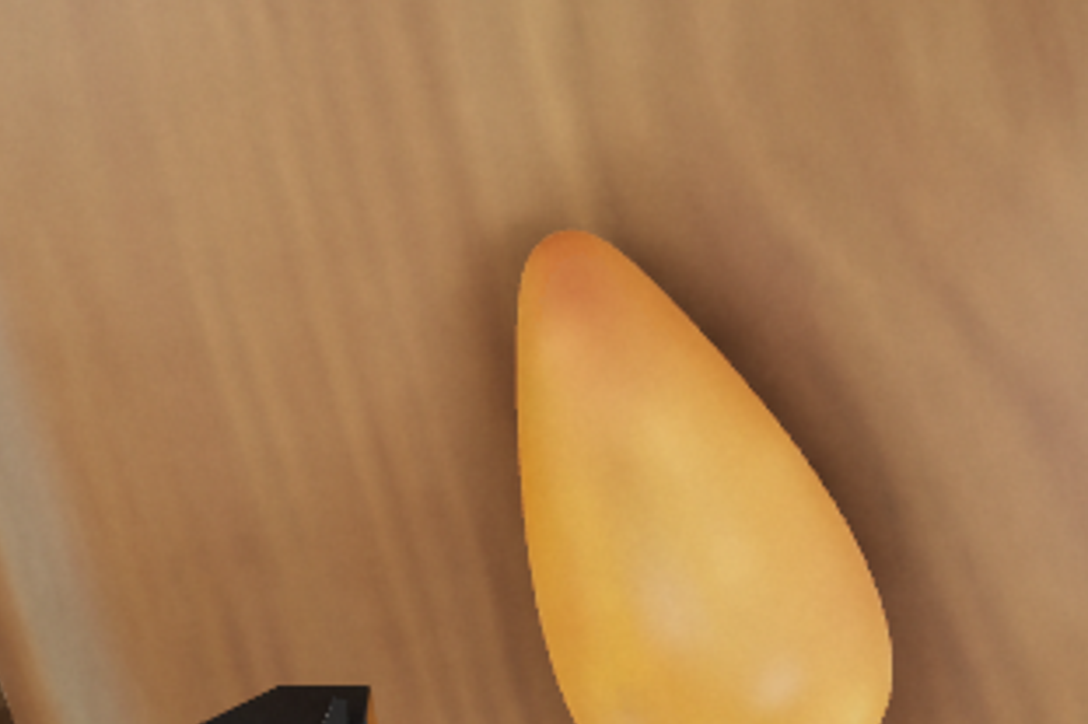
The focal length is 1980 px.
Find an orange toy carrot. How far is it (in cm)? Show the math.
Location: (743, 704)
Edge pixels: (535, 583), (800, 451)
Apparent size = sqrt((800 - 535)^2 + (583 - 451)^2) = 296 px
Physical size: about 2.8 cm
Distance from the camera = focal length * physical size / apparent size = 1980 * 2.8 / 296 = 18.7 cm
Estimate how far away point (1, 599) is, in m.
0.208
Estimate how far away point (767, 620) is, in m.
0.176
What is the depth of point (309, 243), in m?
0.200
